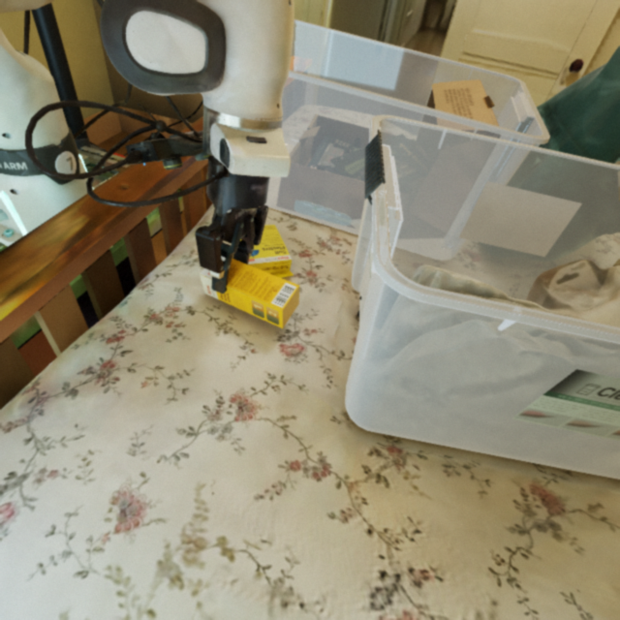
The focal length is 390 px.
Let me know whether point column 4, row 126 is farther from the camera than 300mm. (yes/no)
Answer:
yes
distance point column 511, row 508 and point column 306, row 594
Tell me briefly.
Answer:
Just about 241mm.
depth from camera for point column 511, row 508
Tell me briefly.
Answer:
Around 424mm.
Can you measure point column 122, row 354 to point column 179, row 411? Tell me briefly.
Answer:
Roughly 121mm in a straight line.
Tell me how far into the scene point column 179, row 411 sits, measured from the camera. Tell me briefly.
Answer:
Close to 436mm.
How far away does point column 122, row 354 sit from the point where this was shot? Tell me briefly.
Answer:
About 492mm.
